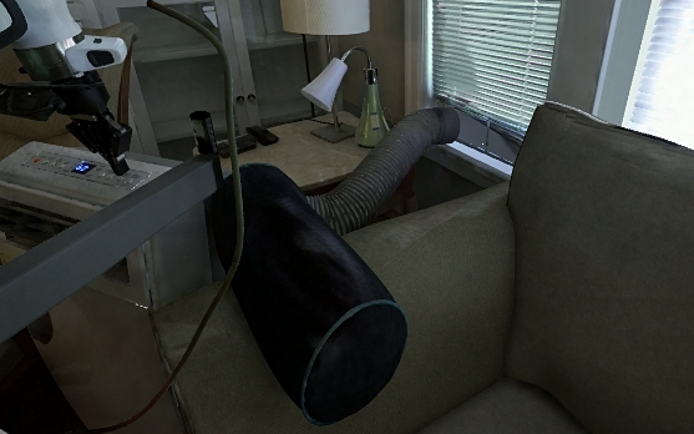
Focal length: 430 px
The camera depth at the navy pillow at (317,354) is 0.466 m.
The camera's distance to pixel (298,16) is greater than its distance to the grey exhaust hose at (358,207) by 0.222 m.
From where the picture was taken, the green desk lamp at (322,91) is about 1.282 m away.
When pixel (667,200) and pixel (444,114) are compared by camera distance, the farther is pixel (444,114).
Between pixel (638,383) and pixel (486,248), the one more in the foreground is pixel (638,383).
